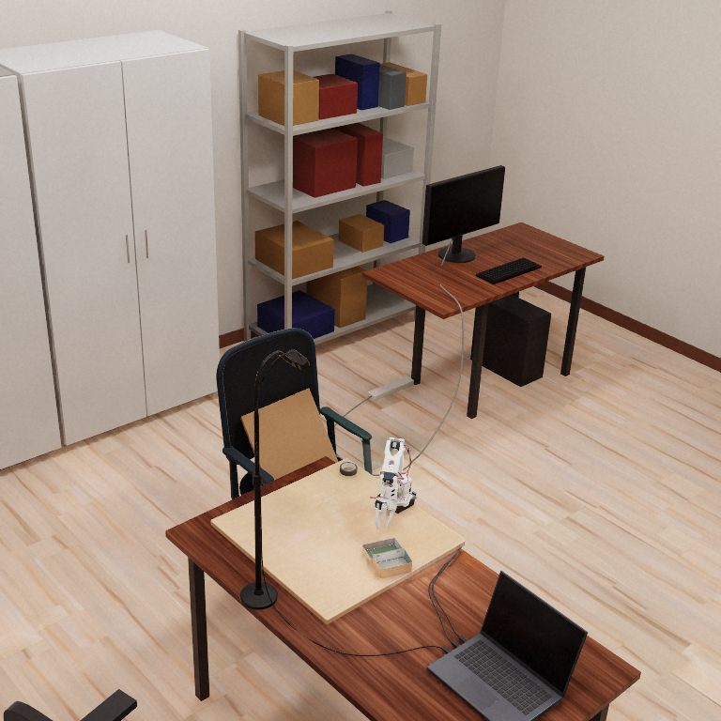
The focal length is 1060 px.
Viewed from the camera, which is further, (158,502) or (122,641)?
(158,502)

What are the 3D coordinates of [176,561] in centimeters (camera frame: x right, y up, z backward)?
(-78.6, -85.8, -450.4)

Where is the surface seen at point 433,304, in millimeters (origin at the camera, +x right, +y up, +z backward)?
(349, 268, -5073)

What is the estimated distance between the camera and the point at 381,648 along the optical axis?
10.050ft

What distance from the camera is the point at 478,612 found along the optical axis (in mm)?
3209

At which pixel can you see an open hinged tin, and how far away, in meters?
(384, 557), 3.360 meters

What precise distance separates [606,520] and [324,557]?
194.7 centimetres

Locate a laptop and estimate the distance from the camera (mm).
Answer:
(535, 667), 2966 mm

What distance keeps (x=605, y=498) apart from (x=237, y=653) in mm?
1960

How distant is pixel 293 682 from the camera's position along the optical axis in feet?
12.892

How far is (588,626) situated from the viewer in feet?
13.942

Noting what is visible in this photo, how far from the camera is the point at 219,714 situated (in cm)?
378.4

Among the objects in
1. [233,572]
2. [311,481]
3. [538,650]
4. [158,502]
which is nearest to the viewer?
[538,650]

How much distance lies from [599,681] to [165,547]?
7.246 feet

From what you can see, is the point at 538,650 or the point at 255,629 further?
the point at 255,629

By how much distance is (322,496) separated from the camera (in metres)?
3.664

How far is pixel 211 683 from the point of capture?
391.1 centimetres

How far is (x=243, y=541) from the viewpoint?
343.4 cm

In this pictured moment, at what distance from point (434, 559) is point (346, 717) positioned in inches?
31.82
